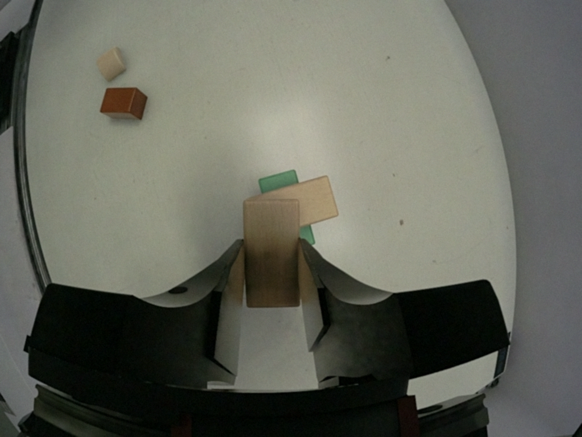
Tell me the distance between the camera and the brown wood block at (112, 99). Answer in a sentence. As far as I can tell, the brown wood block at (112, 99) is 217 mm from the camera.
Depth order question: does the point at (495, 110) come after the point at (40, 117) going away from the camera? yep
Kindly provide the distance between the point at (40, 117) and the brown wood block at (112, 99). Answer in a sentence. The point at (40, 117) and the brown wood block at (112, 99) sit about 179 mm from each other.
